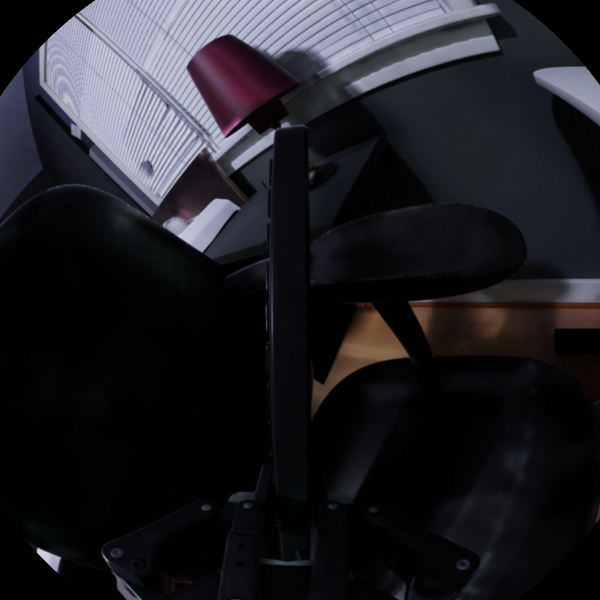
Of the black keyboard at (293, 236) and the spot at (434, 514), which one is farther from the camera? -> the spot at (434, 514)
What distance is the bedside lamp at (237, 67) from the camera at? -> 0.291 metres
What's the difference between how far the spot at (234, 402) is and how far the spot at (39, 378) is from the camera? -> 0.154 metres
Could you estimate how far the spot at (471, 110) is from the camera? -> 0.325 metres
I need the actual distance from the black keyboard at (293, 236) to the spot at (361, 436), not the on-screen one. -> 0.337 metres
